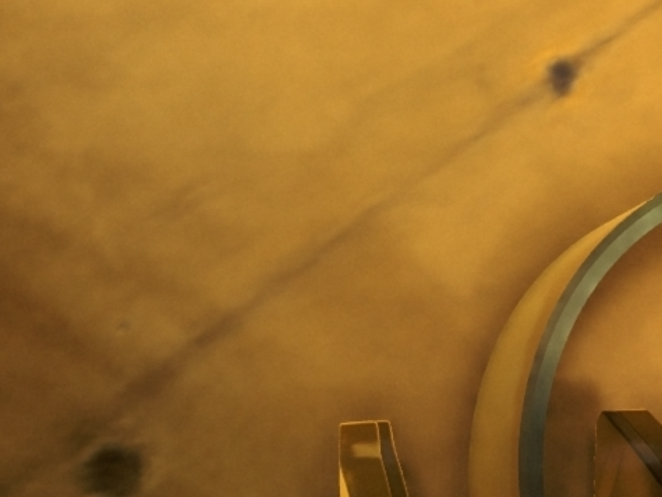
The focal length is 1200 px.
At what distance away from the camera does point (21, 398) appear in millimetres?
176

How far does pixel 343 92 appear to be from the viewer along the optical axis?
0.604ft

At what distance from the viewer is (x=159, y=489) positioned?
0.579 ft

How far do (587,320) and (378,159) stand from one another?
4.0cm

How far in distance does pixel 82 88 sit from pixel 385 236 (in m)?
0.05

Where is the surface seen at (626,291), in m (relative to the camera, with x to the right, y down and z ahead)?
(0.045, 0.007, 0.184)

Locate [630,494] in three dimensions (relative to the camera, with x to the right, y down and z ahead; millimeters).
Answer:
(39, 32, 156)

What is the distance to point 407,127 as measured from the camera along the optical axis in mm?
184

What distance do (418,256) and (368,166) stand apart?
1.6cm

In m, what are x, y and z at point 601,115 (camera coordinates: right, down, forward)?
(0.042, -0.020, 0.186)

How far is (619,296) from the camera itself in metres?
0.18

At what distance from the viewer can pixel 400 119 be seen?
0.604ft

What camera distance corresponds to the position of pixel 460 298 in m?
0.18

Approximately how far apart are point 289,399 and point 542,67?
0.06m

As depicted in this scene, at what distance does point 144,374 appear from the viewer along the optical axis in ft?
0.58

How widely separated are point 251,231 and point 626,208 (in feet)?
0.19

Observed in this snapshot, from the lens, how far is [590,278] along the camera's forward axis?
0.16 m
